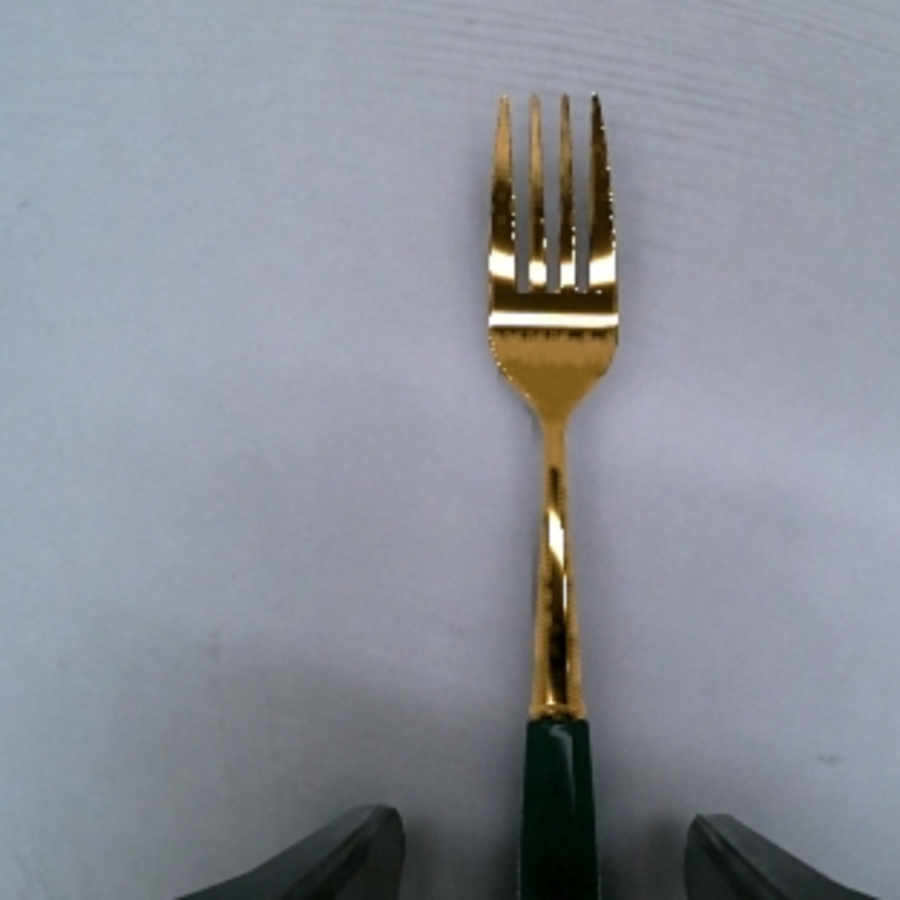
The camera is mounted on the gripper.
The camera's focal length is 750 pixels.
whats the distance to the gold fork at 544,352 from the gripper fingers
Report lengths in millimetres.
approx 76 mm
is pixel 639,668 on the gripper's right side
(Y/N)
Y
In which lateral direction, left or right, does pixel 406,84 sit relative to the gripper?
Pretty sure it's left.
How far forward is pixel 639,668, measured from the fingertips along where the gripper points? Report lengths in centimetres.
Pixel 639,668 is 2.7 cm ahead.
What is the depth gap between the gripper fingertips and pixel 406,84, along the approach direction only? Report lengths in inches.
Around 4.5 in to go.
